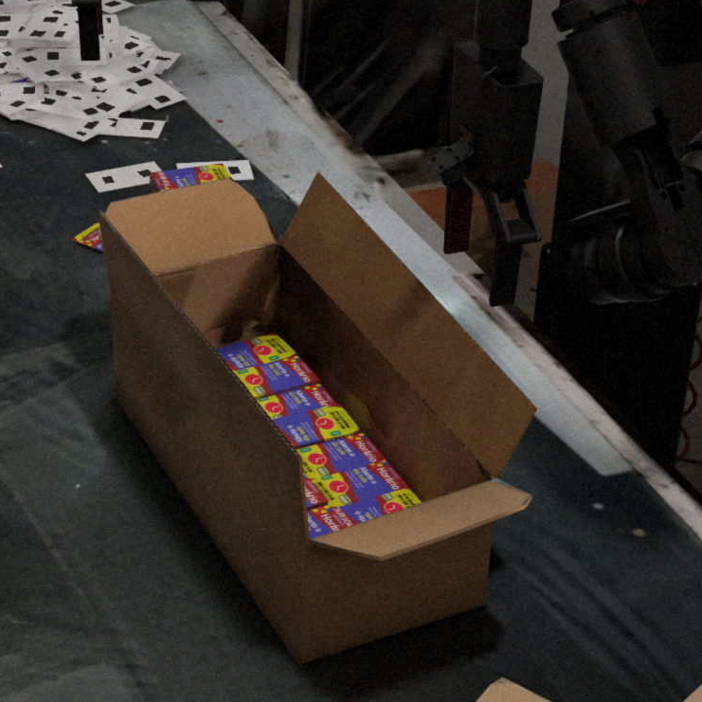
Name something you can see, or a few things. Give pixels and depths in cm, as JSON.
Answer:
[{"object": "brown packing box", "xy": [373, 581], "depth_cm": 182.7}]

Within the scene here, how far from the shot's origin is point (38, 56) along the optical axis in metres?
2.799

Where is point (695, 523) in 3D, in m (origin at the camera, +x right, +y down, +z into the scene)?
(0.333, 0.166, 2.029)

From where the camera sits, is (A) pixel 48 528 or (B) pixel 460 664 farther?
(A) pixel 48 528

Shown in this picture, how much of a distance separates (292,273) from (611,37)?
545 mm

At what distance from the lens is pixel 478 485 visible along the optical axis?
183.1 cm

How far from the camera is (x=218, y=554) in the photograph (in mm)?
1961

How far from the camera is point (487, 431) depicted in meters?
1.860

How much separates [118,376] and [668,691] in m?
0.657

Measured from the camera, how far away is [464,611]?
6.253 ft

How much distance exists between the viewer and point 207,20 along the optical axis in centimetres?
296.0

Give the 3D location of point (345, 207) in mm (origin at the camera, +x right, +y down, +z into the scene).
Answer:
(-6, -143, 2091)

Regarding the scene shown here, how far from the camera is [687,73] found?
2.398 metres

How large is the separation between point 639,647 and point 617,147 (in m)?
0.451

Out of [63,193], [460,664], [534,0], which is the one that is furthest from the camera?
[534,0]

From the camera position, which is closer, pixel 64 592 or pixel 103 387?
pixel 64 592

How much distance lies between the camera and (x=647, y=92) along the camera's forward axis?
1728 mm

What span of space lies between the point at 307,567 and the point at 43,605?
0.881 feet
